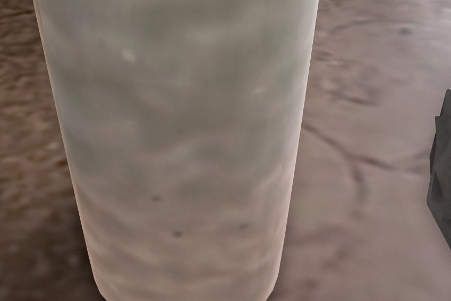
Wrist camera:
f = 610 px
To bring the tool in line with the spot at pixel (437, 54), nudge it right.
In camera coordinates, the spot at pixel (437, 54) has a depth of 11.9 cm.
